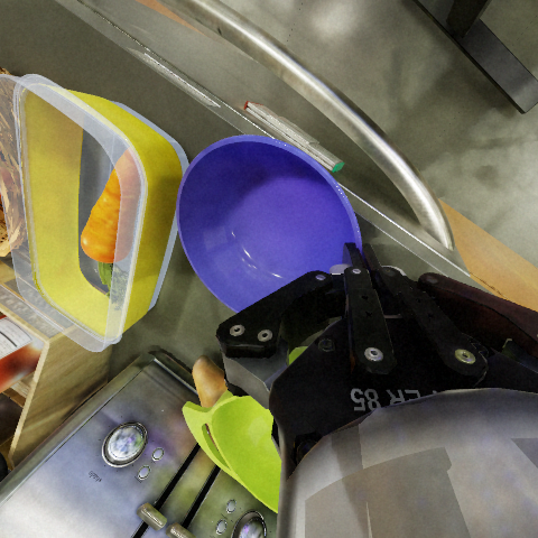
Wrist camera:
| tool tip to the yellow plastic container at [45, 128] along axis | 6.7 centimeters |
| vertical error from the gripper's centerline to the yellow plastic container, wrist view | Up: 7.7 centimeters |
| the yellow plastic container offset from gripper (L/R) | Left: 23.4 centimeters |
